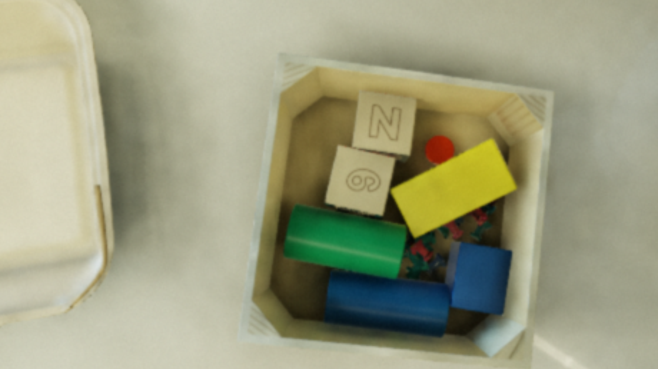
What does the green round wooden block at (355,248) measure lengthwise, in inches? 2.2 in
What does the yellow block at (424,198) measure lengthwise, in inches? 2.3 in
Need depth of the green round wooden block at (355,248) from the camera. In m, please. 0.297 m
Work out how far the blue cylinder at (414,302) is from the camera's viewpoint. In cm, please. 30.6 cm
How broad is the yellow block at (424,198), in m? 0.027 m
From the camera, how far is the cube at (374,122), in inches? 12.2 in
